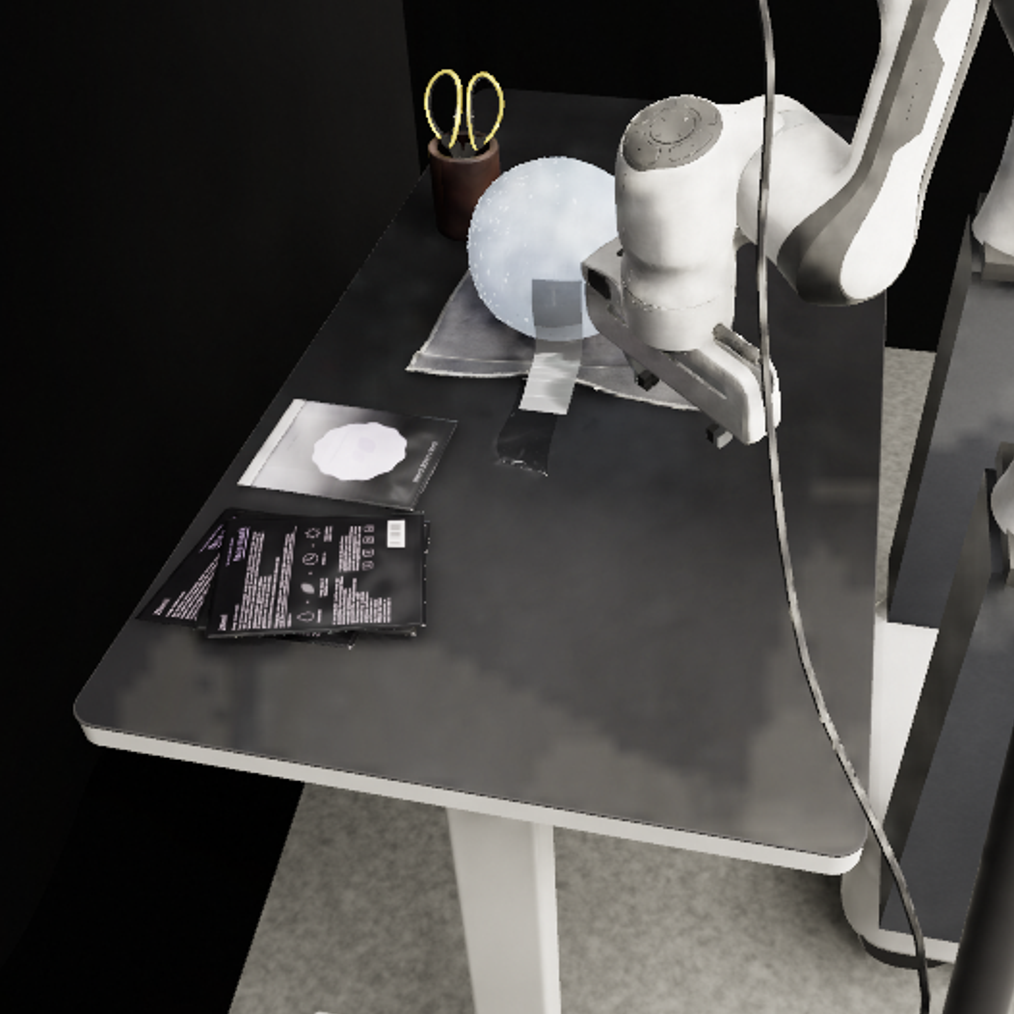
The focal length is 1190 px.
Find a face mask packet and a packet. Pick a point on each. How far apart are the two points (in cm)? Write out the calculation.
Face mask packet: at (282, 561), depth ≈ 100.5 cm
Packet: at (186, 600), depth ≈ 98.8 cm
Offset across the image ≈ 8.2 cm
Depth offset = 100.5 − 98.8 = 1.7 cm
Straight-line distance = √(offset across the image² + depth offset²) = √(8.2² + 1.7²) = 8.4 cm
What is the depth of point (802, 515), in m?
1.068
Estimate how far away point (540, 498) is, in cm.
108.8
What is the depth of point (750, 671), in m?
0.934
